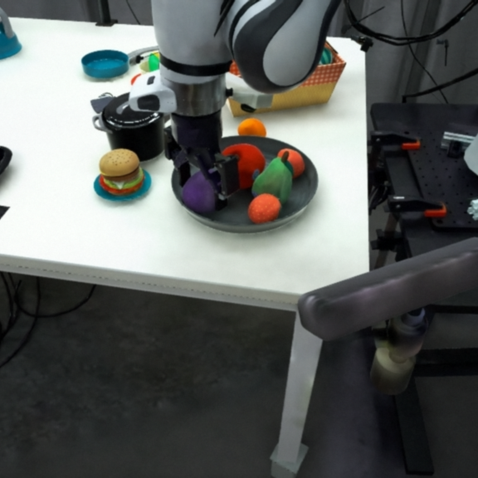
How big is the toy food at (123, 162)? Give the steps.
True size ≈ 6.6 cm
Endpoints: (99, 162), (139, 162)
Size in pixels = 139 − 99 = 40 px
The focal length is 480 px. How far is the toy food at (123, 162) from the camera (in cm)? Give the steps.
Depth = focal length × true size / size in pixels = 480 × 6.6 / 40 = 79.2 cm
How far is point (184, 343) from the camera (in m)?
1.519
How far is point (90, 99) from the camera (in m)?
1.088
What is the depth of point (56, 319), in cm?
158.7
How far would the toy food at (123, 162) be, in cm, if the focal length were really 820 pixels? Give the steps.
Depth = focal length × true size / size in pixels = 820 × 6.6 / 40 = 135.3 cm
